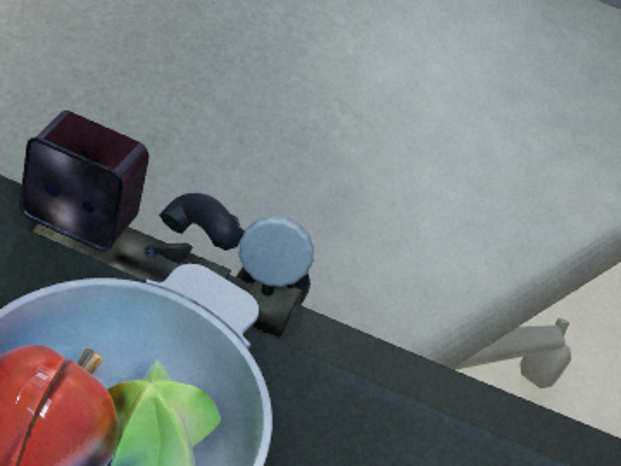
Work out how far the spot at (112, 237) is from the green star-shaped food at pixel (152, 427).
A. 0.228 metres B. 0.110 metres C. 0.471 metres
B.
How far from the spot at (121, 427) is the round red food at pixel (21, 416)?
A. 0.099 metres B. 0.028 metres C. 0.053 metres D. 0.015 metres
C.
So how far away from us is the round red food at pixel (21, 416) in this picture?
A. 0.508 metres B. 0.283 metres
A.
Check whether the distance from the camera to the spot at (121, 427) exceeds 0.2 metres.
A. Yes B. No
A.
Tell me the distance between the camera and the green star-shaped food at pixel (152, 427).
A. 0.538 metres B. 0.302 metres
A.
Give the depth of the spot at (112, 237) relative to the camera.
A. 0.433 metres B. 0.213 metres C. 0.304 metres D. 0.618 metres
D.
